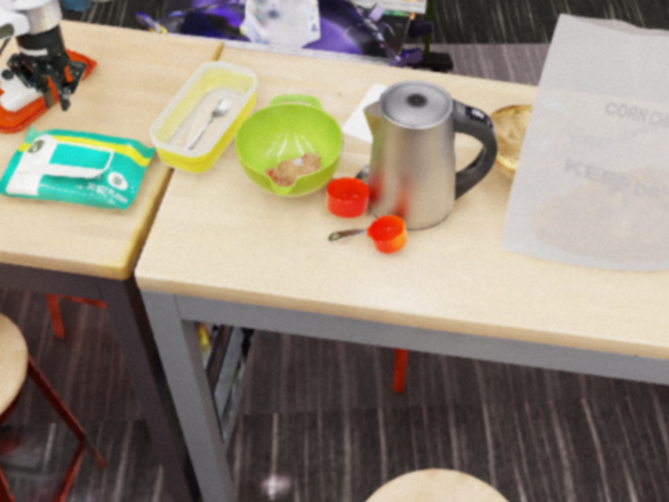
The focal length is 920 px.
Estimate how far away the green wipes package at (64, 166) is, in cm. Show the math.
Real span ≈ 23.4 cm
Endpoints: (9, 159), (142, 176)
Span in the image = √((142 − 9)² + (176 − 159)²) = 134 px
Distance = focal length × real span ÷ span in the image = 920 × 23.4 ÷ 134 = 160.7 cm
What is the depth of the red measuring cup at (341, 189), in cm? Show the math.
Real span ≈ 7.1 cm
Endpoints: (327, 189), (368, 191)
Span in the image = √((368 − 327)² + (191 − 189)²) = 41 px
Distance = focal length × real span ÷ span in the image = 920 × 7.1 ÷ 41 = 159.3 cm
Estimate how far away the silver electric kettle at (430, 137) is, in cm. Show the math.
Real span ≈ 24.5 cm
Endpoints: (428, 82), (434, 225)
Span in the image = √((434 − 428)² + (225 − 82)²) = 143 px
Distance = focal length × real span ÷ span in the image = 920 × 24.5 ÷ 143 = 157.6 cm
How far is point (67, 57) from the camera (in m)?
1.579
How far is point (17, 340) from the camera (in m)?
1.750
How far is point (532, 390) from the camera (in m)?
2.514
